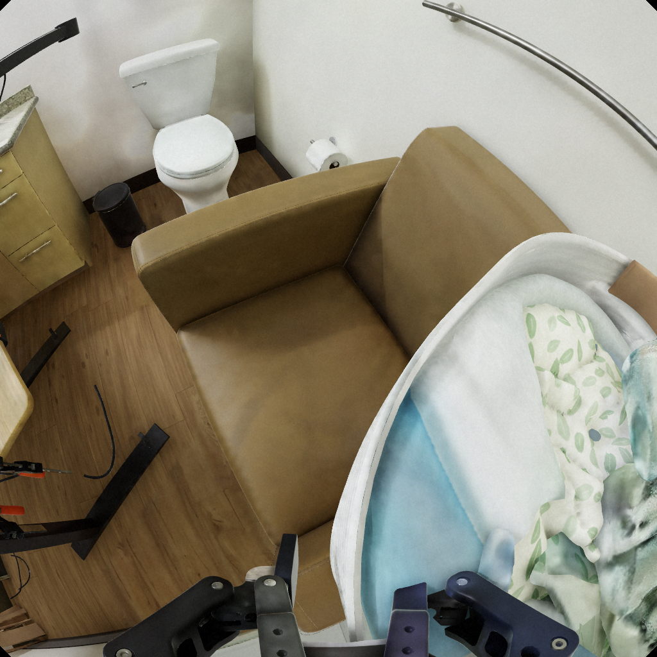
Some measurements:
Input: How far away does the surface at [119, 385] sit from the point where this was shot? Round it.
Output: 43 in
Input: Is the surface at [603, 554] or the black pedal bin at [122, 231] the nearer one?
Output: the surface at [603, 554]
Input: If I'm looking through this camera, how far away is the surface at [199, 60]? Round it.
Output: 39 in
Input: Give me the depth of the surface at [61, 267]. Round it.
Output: 44 in
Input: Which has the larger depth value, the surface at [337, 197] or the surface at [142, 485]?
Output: the surface at [142, 485]
